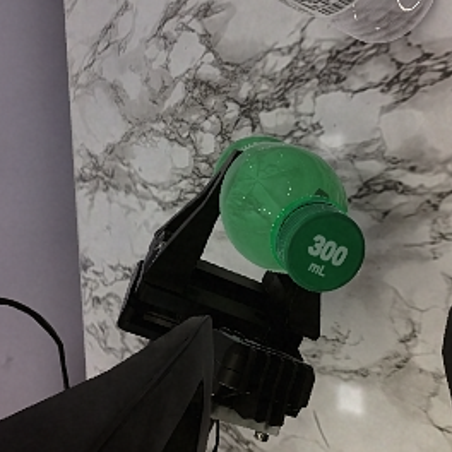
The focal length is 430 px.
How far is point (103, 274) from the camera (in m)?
0.57
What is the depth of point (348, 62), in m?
0.31
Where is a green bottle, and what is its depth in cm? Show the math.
Position in the image: (266, 166)
Endpoints: (227, 237), (316, 154)
Size in pixels = sqrt((316 - 227)**2 + (237 - 154)**2) = 122 px
Real size ~ 5.6 cm
Depth = focal length * real size / size in pixels = 430 * 5.6 / 122 = 19.7 cm
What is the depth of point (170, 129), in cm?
46.0
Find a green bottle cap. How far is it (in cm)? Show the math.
Position in the image: (338, 252)
Endpoints: (289, 216), (351, 279)
Size in pixels = sqrt((351 - 289)**2 + (279 - 216)**2) = 88 px
Real size ~ 3.1 cm
Depth = focal length * real size / size in pixels = 430 * 3.1 / 88 = 15.1 cm
